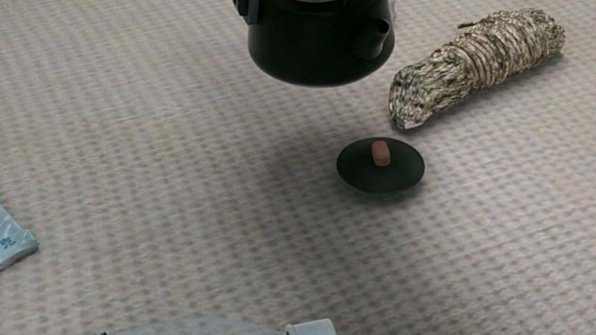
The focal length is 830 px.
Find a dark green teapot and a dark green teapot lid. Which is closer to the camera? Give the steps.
Dark green teapot: at (293, 44), depth ~ 51.1 cm
Dark green teapot lid: at (369, 160), depth ~ 56.4 cm
Comparison: 51.1 < 56.4
Answer: dark green teapot
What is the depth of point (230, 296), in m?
0.49
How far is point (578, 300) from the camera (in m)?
0.49
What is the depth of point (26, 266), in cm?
50.4
